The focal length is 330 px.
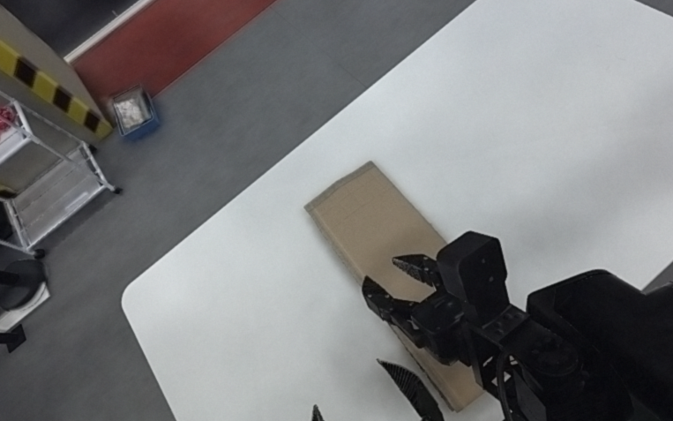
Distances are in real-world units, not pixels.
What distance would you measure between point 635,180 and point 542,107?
0.198 m

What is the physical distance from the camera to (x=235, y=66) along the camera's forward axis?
198.6 centimetres

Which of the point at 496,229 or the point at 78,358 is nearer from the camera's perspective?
the point at 496,229

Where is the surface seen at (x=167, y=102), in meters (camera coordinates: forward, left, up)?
(1.981, 1.021, 0.643)

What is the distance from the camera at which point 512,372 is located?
355 millimetres

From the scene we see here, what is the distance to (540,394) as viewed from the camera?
0.270 m

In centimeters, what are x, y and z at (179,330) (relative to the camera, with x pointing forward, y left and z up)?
(61.8, 30.2, -23.0)

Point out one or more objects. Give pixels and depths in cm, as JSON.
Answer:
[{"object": "black bar", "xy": [37, 282], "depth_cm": 163.5}, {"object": "blue bin", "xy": [138, 113], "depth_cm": 185.8}, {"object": "rack", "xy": [56, 206], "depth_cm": 172.8}]

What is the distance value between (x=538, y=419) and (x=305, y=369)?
36.5cm

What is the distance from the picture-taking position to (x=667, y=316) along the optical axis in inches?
10.70

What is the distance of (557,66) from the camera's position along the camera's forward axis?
2.287 ft

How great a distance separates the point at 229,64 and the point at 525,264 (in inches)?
77.52

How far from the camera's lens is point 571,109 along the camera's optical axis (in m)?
0.658

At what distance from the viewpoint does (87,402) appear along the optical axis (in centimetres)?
139.2

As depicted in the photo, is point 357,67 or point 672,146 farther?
point 357,67

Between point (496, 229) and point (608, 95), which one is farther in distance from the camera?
point (608, 95)

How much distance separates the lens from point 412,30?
1840 millimetres

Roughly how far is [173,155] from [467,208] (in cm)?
168.5
